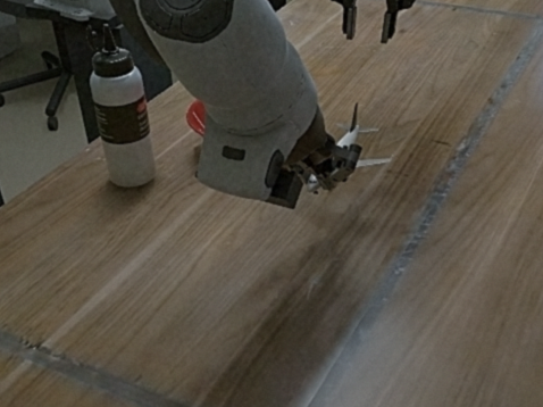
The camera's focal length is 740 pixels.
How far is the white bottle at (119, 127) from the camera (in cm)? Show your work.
Physical size ≈ 6.0 cm
Opposite edges: (99, 131), (148, 122)
Size in pixels = √((148 - 99)² + (131 - 122)²) = 50 px
Depth = focal length × physical size / size in pixels = 740 × 6.0 / 50 = 88.8 cm
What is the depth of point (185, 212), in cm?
88.8
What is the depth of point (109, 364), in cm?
69.5
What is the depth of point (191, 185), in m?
0.933
